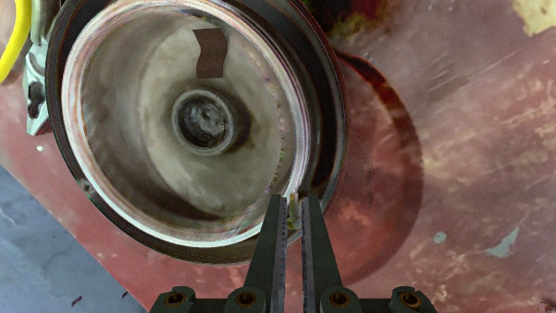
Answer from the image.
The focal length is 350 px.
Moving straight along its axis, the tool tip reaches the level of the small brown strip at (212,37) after 0.07 metres.
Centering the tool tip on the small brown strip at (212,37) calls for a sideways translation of 0.05 metres to the left.
